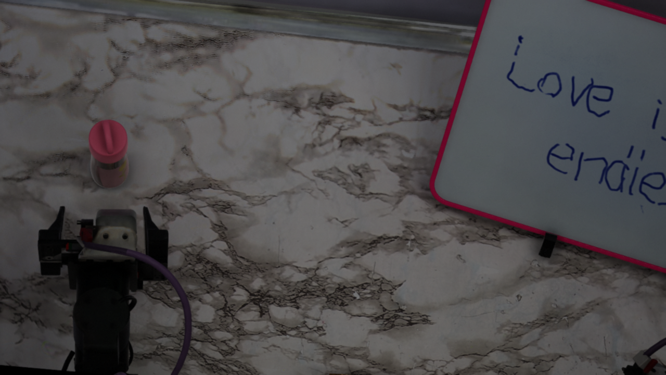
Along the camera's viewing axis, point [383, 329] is 2.53m out.
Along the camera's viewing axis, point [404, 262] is 2.55m out.
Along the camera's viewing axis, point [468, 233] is 2.57m out.
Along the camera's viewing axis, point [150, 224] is 2.45m out.
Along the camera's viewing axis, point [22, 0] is 2.63m out.
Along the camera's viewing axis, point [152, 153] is 2.57m out.
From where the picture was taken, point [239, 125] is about 2.59m away.
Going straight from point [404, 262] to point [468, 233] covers 0.08m.
